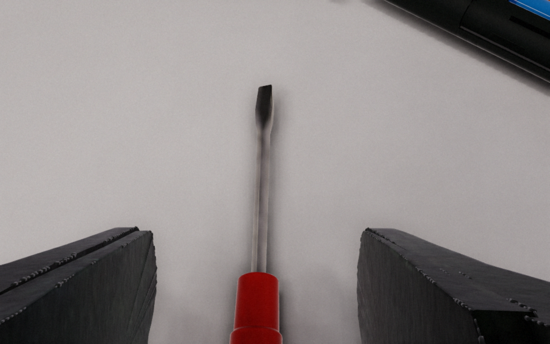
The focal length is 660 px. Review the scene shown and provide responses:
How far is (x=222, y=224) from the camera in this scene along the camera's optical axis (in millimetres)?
147

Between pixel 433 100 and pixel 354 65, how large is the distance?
2.2cm

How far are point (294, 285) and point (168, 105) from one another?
57mm

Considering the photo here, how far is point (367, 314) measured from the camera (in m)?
0.10

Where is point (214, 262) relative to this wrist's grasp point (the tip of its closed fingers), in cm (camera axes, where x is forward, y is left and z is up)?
(4.2, 1.0, -1.2)

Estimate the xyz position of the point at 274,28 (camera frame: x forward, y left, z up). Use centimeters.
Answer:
(17.9, 0.0, 3.9)

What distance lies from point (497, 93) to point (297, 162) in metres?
0.06

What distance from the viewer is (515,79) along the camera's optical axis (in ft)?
0.55

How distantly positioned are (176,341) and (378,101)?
0.08m

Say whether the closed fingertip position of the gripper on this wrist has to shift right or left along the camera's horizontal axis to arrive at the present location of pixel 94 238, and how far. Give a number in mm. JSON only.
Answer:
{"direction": "left", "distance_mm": 21}

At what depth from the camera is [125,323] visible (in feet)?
0.29

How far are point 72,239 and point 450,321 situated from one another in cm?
11.2

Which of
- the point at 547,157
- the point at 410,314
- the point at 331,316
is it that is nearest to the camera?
the point at 410,314

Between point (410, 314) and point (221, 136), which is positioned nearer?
point (410, 314)

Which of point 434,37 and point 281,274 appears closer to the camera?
point 281,274

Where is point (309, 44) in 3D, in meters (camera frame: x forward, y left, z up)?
(0.175, -0.009, 0.034)

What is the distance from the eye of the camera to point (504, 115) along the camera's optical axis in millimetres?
163

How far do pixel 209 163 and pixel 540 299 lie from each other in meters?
0.11

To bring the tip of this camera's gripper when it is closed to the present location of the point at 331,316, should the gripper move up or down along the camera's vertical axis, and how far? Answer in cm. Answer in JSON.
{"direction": "down", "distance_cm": 2.2}

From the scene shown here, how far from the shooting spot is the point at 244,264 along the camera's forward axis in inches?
5.60

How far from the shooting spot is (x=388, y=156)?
15.7 cm

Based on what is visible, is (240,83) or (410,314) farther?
(240,83)

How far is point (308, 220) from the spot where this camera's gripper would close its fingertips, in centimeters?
4.9

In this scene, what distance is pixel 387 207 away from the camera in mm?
149

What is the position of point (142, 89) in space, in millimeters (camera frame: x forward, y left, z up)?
(168, 34, 21)

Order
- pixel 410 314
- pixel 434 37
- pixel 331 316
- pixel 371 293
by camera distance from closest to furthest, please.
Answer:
pixel 410 314 < pixel 371 293 < pixel 331 316 < pixel 434 37

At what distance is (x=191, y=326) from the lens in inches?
5.32
